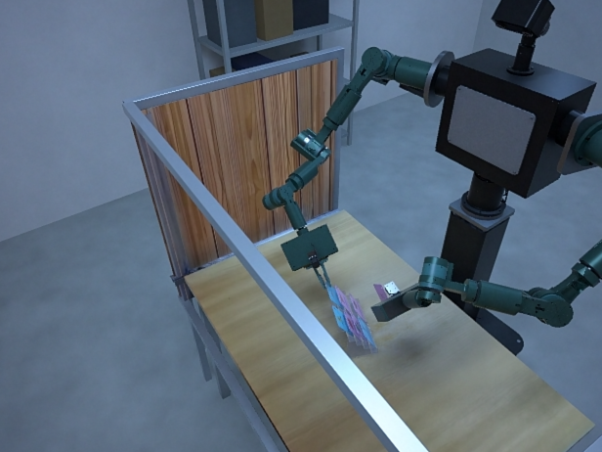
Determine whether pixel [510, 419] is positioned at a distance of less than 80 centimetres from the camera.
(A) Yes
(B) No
(B)

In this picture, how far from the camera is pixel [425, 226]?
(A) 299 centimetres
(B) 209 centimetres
(A)

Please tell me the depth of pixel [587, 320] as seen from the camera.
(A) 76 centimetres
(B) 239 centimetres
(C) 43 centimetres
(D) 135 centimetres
(B)

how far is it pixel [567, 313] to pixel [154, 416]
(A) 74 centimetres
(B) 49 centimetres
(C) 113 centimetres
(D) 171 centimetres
(D)

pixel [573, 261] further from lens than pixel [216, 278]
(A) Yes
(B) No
(A)

